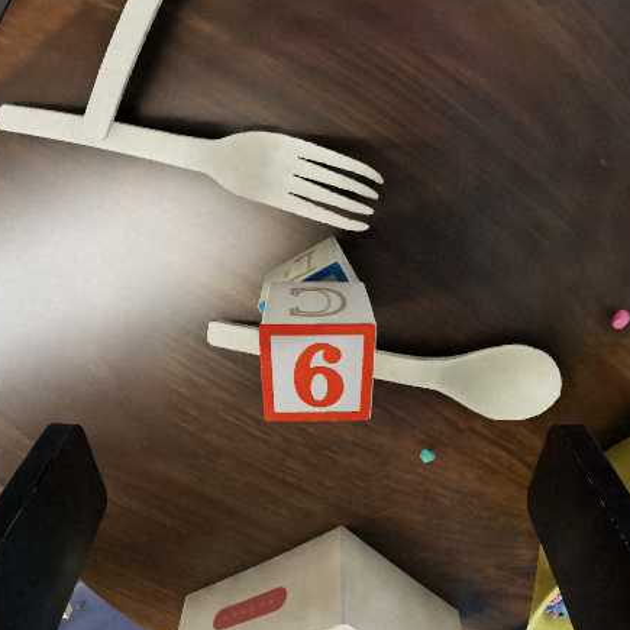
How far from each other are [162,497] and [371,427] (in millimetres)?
117

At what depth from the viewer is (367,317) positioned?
118 millimetres

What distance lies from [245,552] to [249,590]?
0.073 ft

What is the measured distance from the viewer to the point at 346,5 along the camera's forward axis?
134mm

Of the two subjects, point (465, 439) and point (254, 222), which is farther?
point (465, 439)

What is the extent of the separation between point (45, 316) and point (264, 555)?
0.173 m

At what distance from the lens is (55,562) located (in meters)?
0.061

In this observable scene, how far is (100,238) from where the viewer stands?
169 millimetres

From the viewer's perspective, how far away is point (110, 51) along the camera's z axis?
12.9cm

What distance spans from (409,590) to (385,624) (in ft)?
0.150

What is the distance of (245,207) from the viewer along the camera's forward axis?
164 mm

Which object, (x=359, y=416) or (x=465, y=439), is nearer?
(x=359, y=416)

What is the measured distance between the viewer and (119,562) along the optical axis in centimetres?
25.5

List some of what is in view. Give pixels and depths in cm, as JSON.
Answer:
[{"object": "fork", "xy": [270, 158], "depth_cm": 15.5}, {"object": "block", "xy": [335, 361], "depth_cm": 11.9}, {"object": "spoon", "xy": [510, 385], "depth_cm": 18.9}, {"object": "wooden box", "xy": [343, 569], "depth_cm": 20.2}]

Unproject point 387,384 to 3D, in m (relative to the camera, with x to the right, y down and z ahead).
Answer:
(0.030, 0.029, 0.193)

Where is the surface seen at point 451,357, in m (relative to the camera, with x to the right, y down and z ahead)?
(0.053, 0.016, 0.179)

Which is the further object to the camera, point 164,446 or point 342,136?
point 164,446

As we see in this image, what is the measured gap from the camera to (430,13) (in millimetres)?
133
